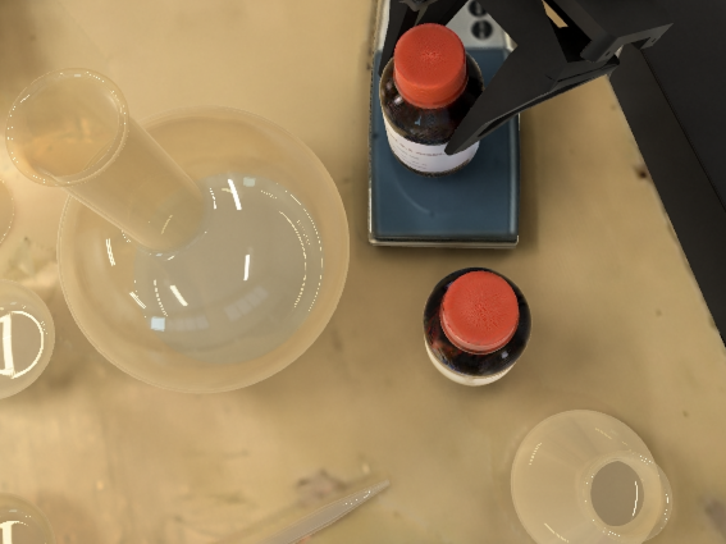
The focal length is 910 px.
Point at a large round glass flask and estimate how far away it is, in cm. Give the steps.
Location: (254, 265)
Opposite edges: (130, 374), (201, 104)
Apparent size = sqrt((201 - 130)^2 + (374 - 104)^2) = 279 px
Physical size ≈ 11.6 cm
Distance from the camera = focal length * physical size / apparent size = 910 * 11.6 / 279 = 37.8 cm
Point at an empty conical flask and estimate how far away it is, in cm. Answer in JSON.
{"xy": [551, 478], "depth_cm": 36.8}
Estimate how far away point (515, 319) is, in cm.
34.7
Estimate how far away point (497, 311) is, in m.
0.348
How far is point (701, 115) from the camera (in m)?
1.028
